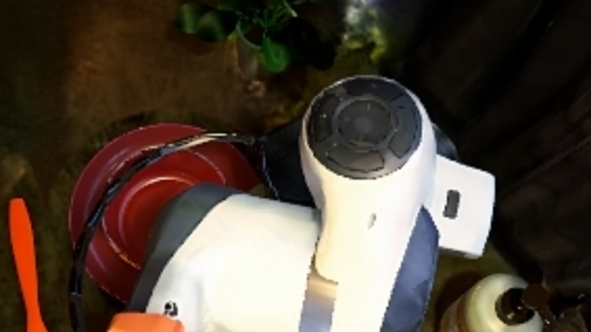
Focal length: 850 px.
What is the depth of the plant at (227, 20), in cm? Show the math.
Real size ≈ 12.8 cm
Endpoints: (173, 20), (306, 20)
Size in pixels = 306 − 173 = 133 px
Distance from the camera = focal length × real size / size in pixels = 850 × 12.8 / 133 = 81.8 cm
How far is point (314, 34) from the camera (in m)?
0.763
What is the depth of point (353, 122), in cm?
49.5
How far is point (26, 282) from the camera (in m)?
0.789
